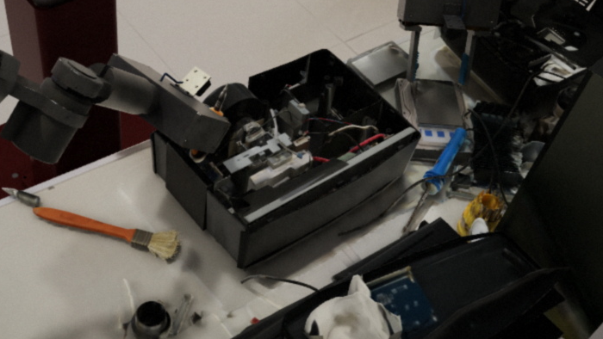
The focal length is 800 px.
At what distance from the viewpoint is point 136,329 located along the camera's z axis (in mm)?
954

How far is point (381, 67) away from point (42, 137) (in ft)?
2.23

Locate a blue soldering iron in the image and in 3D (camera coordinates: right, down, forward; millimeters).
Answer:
(439, 165), at (200, -6, 1171)

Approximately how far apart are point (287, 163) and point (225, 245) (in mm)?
138

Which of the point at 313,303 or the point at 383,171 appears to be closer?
the point at 313,303

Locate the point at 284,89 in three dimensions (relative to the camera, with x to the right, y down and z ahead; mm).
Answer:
(-24, -114, 1142)

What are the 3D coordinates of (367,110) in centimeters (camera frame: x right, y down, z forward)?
(9.5, -8.5, 115.7)

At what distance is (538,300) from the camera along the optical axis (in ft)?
3.04

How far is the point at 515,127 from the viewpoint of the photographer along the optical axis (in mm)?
1249

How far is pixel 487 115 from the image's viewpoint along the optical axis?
125.9 cm

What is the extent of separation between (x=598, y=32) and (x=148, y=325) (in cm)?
94.0

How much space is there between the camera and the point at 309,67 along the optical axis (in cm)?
123.2

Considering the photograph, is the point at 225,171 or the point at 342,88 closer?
the point at 225,171

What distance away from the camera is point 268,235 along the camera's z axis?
1014mm

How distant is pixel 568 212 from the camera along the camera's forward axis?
935mm

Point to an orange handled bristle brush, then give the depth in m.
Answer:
(135, 237), 1.040 m

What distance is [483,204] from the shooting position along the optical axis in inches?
43.94

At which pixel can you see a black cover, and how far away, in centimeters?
(475, 309), 91.9 centimeters

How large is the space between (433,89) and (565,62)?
221 millimetres

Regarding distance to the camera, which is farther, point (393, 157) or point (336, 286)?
point (393, 157)

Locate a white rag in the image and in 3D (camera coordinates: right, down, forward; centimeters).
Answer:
(362, 324), at (6.4, 16.6, 86.4)
